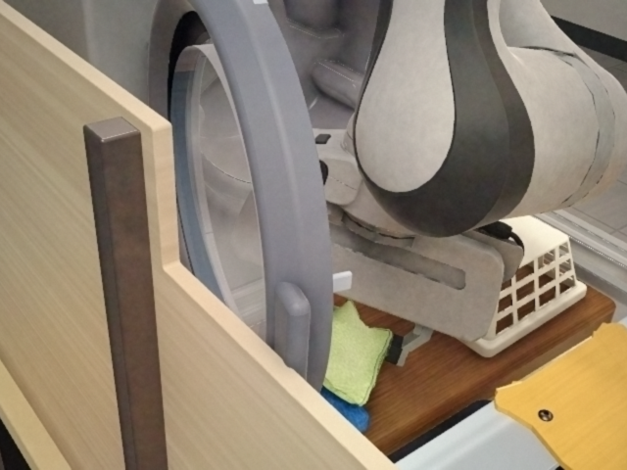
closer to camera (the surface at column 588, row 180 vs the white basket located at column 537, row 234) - the surface at column 588, row 180
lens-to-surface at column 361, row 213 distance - 21 inches
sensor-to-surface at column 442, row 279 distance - 22 inches
